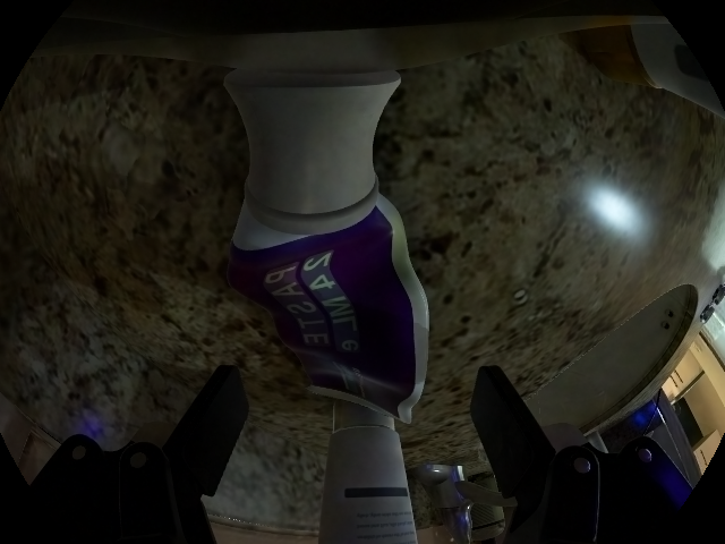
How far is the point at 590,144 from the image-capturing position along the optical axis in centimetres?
6.4

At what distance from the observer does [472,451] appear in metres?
0.245

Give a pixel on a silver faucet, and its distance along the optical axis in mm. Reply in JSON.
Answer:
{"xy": [450, 491], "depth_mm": 256}

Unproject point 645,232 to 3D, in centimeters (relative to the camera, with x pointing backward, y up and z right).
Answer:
(-8.4, 2.0, 14.4)

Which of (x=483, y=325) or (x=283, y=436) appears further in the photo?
(x=283, y=436)

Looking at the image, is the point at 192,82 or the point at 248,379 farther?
the point at 248,379

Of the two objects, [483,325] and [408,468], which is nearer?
[483,325]

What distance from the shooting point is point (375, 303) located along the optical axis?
0.265 feet

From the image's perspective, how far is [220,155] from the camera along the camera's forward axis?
0.219ft

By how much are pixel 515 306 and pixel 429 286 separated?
4.5 centimetres

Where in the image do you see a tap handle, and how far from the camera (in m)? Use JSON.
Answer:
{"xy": [451, 521], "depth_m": 0.226}

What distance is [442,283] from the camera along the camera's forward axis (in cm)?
9.7

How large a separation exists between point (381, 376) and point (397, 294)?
0.031 m

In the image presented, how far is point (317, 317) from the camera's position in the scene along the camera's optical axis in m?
0.079

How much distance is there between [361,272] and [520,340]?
3.95 inches

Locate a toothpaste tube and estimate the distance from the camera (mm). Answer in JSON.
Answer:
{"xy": [323, 285], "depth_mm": 74}

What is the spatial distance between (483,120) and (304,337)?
84 millimetres

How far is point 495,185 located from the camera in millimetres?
75

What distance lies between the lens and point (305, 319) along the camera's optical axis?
3.08 inches

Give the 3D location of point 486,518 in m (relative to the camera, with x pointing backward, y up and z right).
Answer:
(-0.276, -0.392, 0.197)
